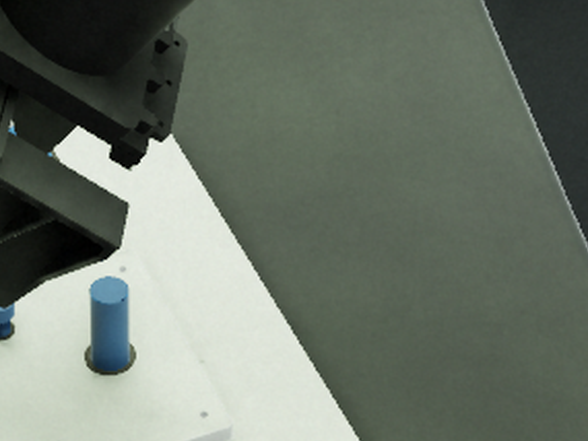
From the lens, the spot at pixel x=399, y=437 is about 0.951m away.
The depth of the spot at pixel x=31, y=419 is 0.929m.
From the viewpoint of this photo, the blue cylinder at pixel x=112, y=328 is 0.931m away.
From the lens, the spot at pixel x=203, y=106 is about 1.093m away.
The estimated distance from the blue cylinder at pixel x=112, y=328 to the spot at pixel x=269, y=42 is 0.247m.
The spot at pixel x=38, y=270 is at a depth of 0.774m.
